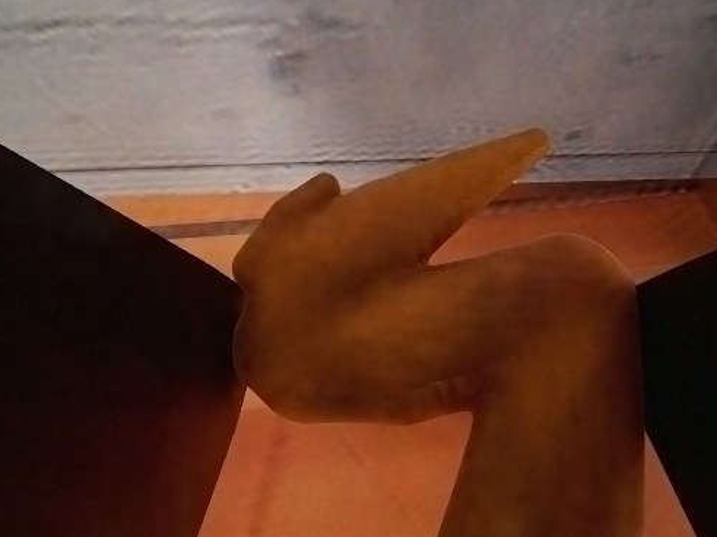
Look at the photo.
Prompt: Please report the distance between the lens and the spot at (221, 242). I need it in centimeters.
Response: 20.7 cm

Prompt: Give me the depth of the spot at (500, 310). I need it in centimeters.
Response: 8.4 cm

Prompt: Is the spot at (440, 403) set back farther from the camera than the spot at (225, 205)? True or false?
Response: false

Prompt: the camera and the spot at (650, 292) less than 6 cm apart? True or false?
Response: false

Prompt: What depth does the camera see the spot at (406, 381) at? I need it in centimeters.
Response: 8.4 cm

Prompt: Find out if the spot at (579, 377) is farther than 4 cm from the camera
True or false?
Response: true

